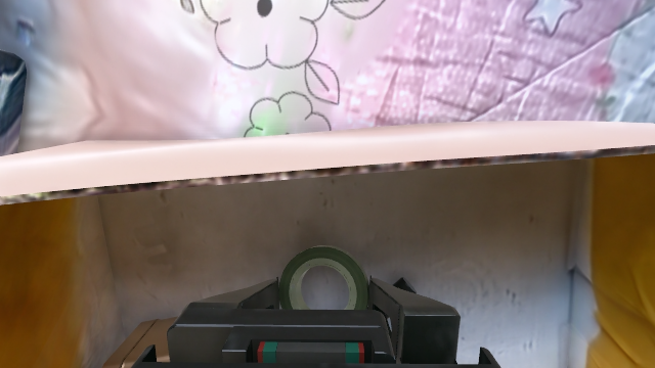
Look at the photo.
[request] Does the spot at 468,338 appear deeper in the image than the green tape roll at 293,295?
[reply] Yes.
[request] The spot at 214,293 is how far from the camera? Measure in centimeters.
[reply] Around 21.4 cm.
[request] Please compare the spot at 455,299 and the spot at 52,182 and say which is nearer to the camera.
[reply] The spot at 52,182.
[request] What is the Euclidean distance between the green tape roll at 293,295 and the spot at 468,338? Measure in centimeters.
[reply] Around 12.6 cm.
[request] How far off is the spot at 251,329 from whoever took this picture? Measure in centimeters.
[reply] Around 9.9 cm.
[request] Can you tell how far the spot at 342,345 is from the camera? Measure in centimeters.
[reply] Around 9.4 cm.
